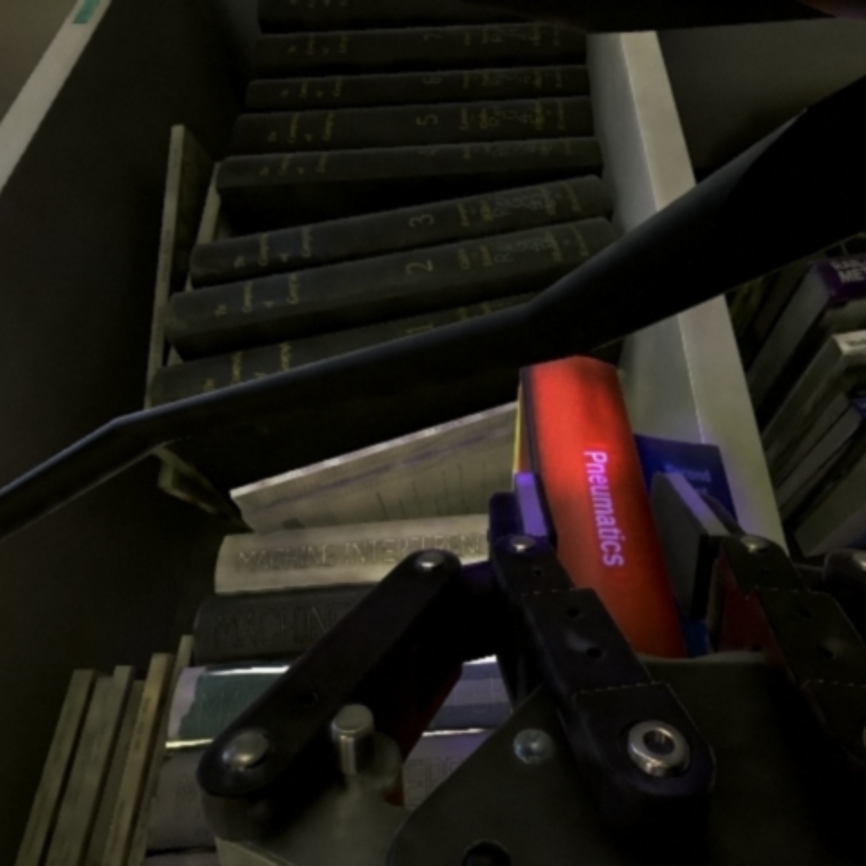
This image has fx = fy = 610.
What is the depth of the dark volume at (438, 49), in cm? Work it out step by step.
Real size ~ 28.0 cm
Opposite edges: (254, 58), (585, 42)
Size in the image = sqrt((585 - 254)**2 + (58 - 42)**2) = 331 px
Depth = focal length * real size / size in the image = 610 * 28.0 / 331 = 51.6 cm
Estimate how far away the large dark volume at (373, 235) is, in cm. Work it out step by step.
Real size ~ 28.2 cm
Opposite edges: (189, 265), (611, 197)
Size in the image = sqrt((611 - 189)**2 + (265 - 197)**2) = 427 px
Depth = focal length * real size / size in the image = 610 * 28.2 / 427 = 40.3 cm
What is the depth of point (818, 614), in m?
0.091
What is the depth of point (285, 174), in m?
0.444
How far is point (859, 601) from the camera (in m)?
0.109
